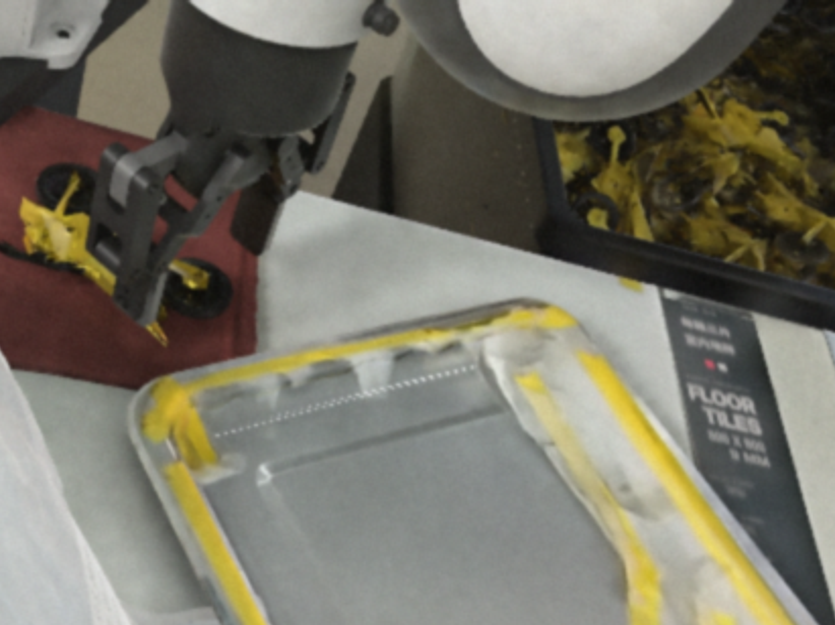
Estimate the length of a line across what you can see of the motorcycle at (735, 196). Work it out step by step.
Real size ≈ 14.3 cm
Opposite edges: (662, 153), (828, 251)
Apparent size = √((828 - 662)² + (251 - 153)²) = 193 px
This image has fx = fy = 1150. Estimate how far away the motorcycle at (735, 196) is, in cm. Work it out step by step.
Depth = focal length × real size / apparent size = 1150 × 14.3 / 193 = 85.2 cm
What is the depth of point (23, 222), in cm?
58.0
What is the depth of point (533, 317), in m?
0.611
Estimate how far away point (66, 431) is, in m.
0.509
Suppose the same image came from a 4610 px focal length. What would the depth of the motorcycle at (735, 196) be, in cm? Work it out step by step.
Depth = focal length × real size / apparent size = 4610 × 14.3 / 193 = 341.6 cm
